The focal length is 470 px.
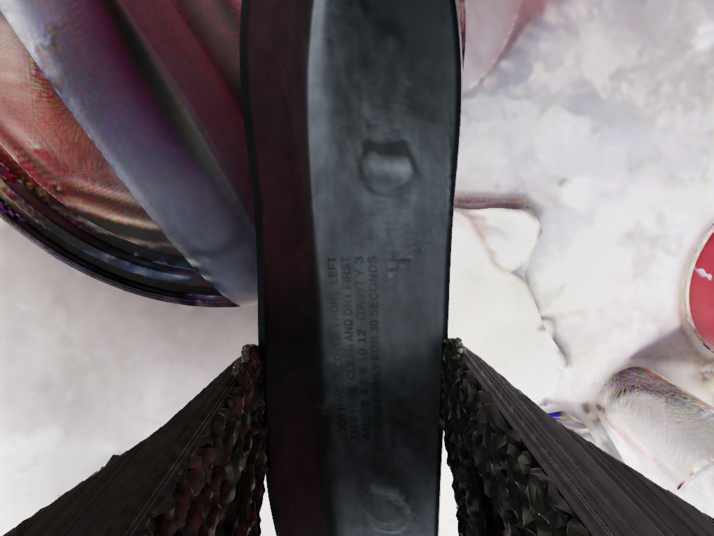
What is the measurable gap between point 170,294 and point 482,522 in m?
0.123

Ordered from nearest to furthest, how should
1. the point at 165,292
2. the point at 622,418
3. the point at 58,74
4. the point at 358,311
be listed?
the point at 358,311, the point at 58,74, the point at 165,292, the point at 622,418

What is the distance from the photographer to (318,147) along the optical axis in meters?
0.087

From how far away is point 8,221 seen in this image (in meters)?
0.149

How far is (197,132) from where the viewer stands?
122 mm

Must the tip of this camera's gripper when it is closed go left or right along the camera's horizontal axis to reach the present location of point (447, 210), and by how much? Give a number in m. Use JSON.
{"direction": "right", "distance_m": 0.017}

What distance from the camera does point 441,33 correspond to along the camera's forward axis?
0.075m

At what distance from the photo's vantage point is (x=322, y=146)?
0.284ft

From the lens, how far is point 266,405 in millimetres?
91

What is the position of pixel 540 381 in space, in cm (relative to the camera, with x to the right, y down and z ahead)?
(15.3, 9.5, 39.1)

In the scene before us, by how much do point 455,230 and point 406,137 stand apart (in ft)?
0.825

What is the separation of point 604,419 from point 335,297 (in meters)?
0.375

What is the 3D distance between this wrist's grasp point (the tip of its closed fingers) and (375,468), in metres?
0.027

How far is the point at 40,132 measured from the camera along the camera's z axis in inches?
5.70

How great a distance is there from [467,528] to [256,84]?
0.082 metres

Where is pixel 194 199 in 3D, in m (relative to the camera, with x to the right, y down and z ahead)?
(-0.045, -0.019, 0.128)

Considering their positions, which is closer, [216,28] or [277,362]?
[277,362]

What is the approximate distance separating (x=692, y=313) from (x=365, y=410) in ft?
1.231

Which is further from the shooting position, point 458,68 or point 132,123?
point 132,123

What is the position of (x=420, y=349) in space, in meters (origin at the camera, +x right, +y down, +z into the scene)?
(0.013, 0.017, 0.098)

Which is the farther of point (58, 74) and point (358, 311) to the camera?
point (58, 74)

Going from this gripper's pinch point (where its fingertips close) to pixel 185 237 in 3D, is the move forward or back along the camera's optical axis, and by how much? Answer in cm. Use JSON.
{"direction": "forward", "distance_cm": 3.4}

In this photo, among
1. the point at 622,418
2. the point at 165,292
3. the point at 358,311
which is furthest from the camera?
the point at 622,418

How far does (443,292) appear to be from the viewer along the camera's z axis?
0.093 metres

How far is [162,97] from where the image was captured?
0.119 m

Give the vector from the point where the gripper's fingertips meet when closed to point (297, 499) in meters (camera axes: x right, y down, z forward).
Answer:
(-0.013, 0.029, 0.002)
